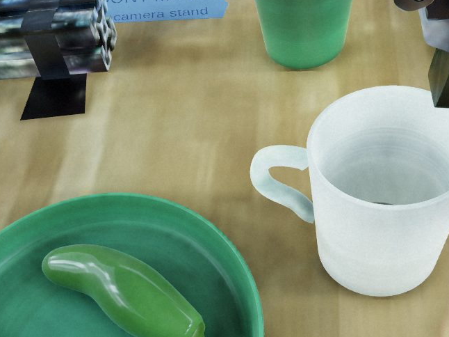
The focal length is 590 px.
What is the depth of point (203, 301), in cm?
32.0
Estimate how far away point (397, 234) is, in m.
0.254
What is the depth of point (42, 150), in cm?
41.3
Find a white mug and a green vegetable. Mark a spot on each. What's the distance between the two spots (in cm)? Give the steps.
White mug: pixel (401, 145), depth ~ 30.0 cm
Green vegetable: pixel (135, 308), depth ~ 28.9 cm
Offset across the image ~ 15.7 cm
Depth offset = 30.0 - 28.9 = 1.1 cm
Distance = sqrt(offset across the image**2 + depth offset**2) = sqrt(15.7**2 + 1.1**2) = 15.7 cm
